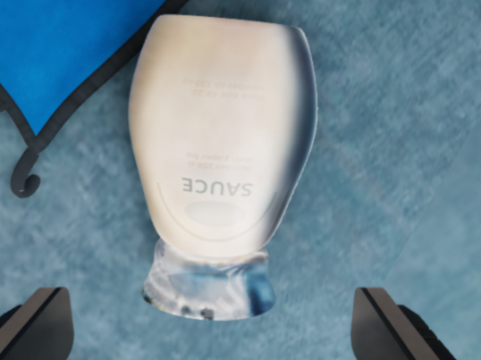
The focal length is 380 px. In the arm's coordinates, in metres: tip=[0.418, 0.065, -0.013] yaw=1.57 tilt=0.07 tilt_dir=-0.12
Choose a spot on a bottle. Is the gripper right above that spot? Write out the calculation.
Bottle: at (235, 175)
Going straight down, the gripper lands at: (218, 217)
Error right in the image ≈ 0.008 m
Error up in the image ≈ 0.022 m
Image right, in the arm's axes = (cos(yaw), sin(yaw)) = (cos(1.57), sin(1.57)) = (0.001, 1.000)
Image up, in the arm's axes = (-sin(yaw), cos(yaw)) = (-1.000, 0.001)
Move = error right × image right + error up × image up = 0.008 × (0.001, 1.000) + 0.022 × (-1.000, 0.001) = (-0.022, 0.008) m
New position = tip + move = (0.418, 0.065) + (-0.022, 0.008) = (0.396, 0.073) m
Distance to move = √((-0.022)² + 0.008²) = 0.023 m
Lined up (within 0.02 m)? 0.023 ≥ 0.02, so no
